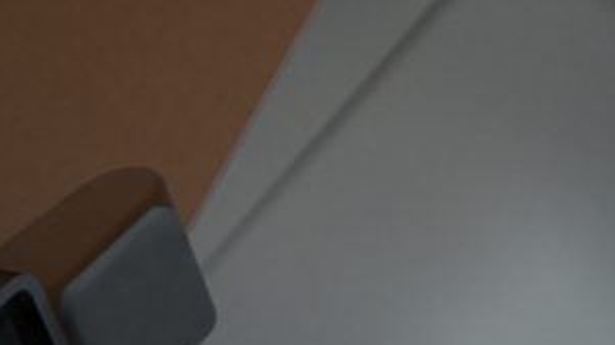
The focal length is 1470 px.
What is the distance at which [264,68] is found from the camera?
0.662 metres

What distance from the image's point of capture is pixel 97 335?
0.203m

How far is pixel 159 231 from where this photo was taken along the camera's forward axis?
0.691 ft

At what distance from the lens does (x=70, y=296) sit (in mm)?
200

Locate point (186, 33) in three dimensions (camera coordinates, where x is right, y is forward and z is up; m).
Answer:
(-0.055, 0.663, 0.063)

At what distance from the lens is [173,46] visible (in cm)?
66.5

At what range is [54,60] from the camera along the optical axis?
0.675 meters

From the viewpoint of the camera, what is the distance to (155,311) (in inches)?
8.32

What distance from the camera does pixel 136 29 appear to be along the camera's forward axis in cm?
66.5

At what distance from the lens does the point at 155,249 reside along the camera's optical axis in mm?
210
